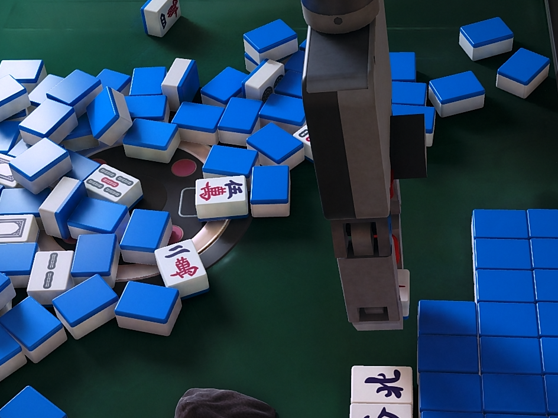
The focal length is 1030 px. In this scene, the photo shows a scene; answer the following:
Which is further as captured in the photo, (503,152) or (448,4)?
(448,4)

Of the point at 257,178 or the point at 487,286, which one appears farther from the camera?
the point at 257,178

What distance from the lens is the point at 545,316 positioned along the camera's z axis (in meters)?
0.80

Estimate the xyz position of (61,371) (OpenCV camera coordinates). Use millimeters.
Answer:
(-175, 130, 825)

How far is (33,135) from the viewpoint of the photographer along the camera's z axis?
0.97 meters

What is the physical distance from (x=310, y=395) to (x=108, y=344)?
17.4cm

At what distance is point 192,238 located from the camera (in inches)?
36.15

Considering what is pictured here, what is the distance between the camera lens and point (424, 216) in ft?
3.01

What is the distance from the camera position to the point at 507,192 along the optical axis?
0.93m

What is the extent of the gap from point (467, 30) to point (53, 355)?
0.54 m

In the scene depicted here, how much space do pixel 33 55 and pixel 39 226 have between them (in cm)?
26.9

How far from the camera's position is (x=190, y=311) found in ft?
2.82

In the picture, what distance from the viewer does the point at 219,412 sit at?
75.5cm

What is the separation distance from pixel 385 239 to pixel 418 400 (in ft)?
0.56

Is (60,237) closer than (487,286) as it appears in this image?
No

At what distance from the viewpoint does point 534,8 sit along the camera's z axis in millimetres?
1120

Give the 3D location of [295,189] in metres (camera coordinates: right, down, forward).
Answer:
(0.016, -0.018, 0.951)
